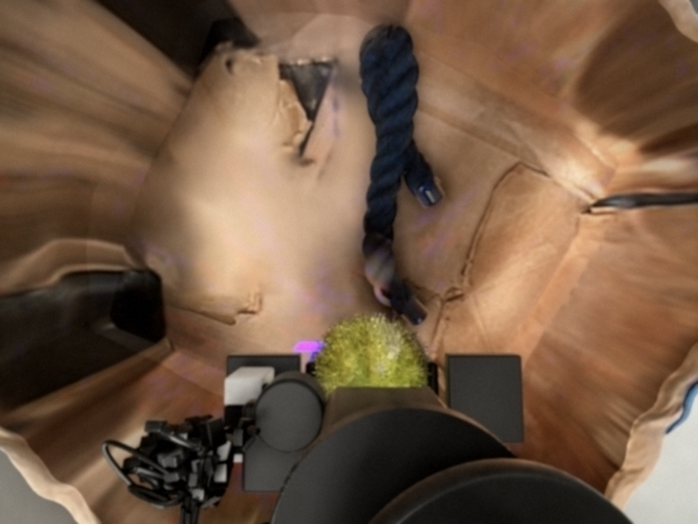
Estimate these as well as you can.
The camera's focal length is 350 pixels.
Query: Range to the dark blue rope toy at column 394, row 80 in centimetres? Answer in JSON.
Result: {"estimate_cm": 16.9}
Query: Say which is more distant from the camera: the point at column 67, row 209 or the green plush toy at column 361, row 361. Answer in JSON.
Result: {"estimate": "point at column 67, row 209"}
Query: Checking: how far is the point at column 523, row 203 from my camera right now in centimetres? Answer in JSON.
Result: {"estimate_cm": 20.0}
Query: farther from camera: the point at column 458, row 378 than the point at column 532, row 312? Answer in JSON.
Result: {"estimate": false}
Query: What is the direct line distance between the green plush toy at column 361, row 361 and the point at column 458, row 378 in centimetres? Answer in JSON.
Result: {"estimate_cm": 3.4}
Query: what depth is the point at column 50, row 173 at
I need it in centimetres. Answer in JSON.
Result: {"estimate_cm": 12.7}
